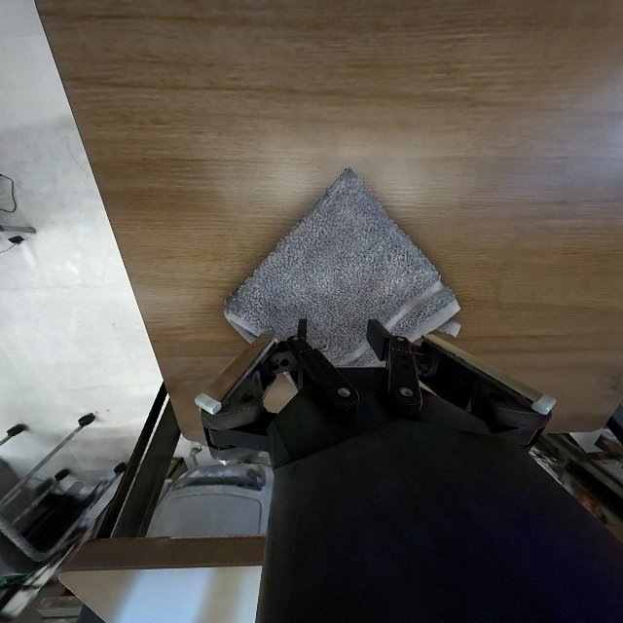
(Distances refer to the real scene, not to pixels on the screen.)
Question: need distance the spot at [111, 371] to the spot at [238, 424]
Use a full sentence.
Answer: A string stretched from the spot at [111, 371] to the spot at [238, 424] would measure 1.538 m.

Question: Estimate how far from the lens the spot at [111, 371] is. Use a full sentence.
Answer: The distance between the camera and the spot at [111, 371] comes out to 1.055 m.

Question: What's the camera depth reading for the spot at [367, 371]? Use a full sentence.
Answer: The distance from the camera to the spot at [367, 371] is 0.096 m.

